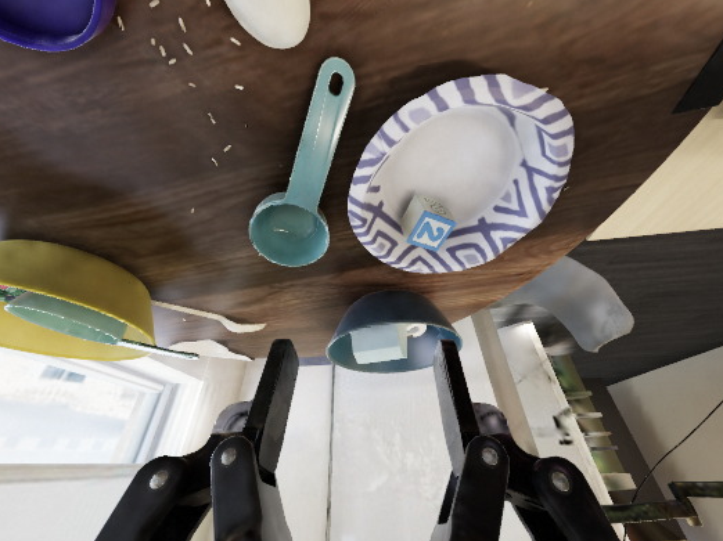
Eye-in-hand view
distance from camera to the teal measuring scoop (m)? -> 0.235m
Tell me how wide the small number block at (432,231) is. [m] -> 0.041m
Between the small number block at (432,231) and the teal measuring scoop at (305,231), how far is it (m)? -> 0.115m
